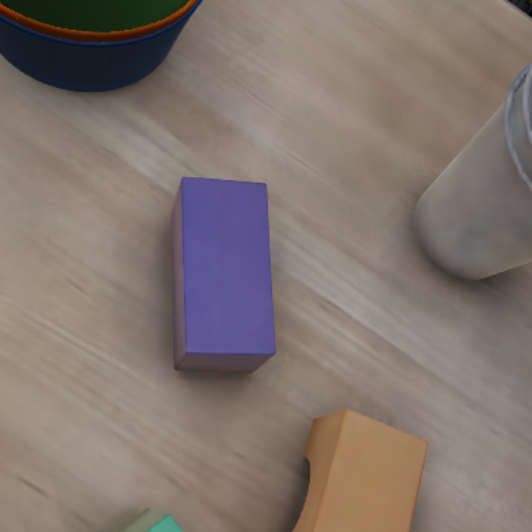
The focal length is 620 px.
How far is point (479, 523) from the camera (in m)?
0.29
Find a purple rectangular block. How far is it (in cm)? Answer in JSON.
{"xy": [211, 222], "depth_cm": 25.6}
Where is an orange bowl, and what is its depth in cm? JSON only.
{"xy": [60, 34], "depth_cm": 24.6}
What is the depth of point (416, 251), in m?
0.32
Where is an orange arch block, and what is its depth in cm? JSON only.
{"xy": [356, 497], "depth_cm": 23.9}
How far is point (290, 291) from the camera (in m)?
0.30
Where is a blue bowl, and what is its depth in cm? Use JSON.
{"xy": [75, 68], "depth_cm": 27.3}
